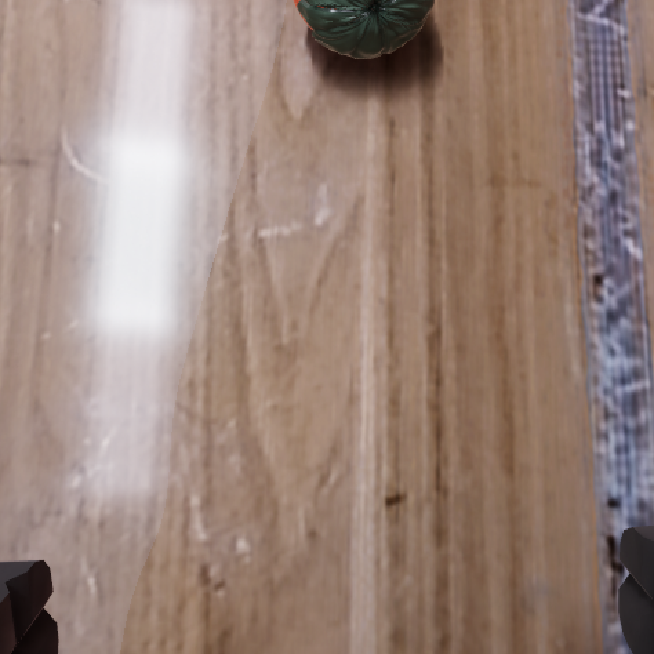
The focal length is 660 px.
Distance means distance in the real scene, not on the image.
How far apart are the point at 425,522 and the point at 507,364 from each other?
0.172 feet

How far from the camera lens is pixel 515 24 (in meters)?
0.216

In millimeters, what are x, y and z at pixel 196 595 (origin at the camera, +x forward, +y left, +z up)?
(181, 35, -73)

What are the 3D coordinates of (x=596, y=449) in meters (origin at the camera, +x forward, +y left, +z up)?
(0.194, -0.081, -0.037)

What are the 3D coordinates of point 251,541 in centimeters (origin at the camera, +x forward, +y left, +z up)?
(18.4, 2.1, -6.0)

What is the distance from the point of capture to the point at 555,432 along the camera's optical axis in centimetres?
19.4

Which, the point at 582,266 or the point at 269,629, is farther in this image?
the point at 582,266

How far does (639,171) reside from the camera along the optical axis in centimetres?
21.0

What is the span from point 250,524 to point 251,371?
4.3 centimetres

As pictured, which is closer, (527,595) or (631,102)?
(527,595)

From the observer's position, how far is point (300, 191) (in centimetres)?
20.2

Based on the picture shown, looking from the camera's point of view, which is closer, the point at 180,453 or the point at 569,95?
the point at 180,453

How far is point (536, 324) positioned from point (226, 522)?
10.8 centimetres

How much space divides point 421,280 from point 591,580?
0.100 m

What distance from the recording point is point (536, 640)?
18.4 centimetres

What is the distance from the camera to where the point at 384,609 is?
183 millimetres

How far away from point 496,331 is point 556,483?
48mm

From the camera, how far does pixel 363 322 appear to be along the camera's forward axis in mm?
196

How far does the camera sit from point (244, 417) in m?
0.190

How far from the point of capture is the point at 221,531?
0.184m
